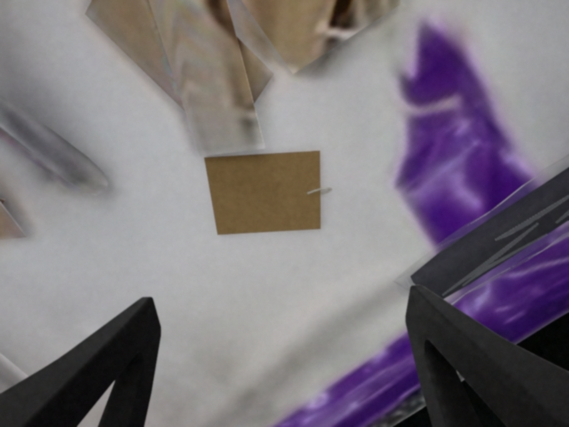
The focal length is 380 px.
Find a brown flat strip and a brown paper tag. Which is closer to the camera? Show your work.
Brown flat strip: pixel (202, 45), depth ≈ 13.8 cm
Brown paper tag: pixel (238, 208), depth ≈ 17.8 cm
Comparison: 13.8 < 17.8
Answer: brown flat strip
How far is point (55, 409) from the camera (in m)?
0.06
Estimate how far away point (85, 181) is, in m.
0.16
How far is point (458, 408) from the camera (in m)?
0.09
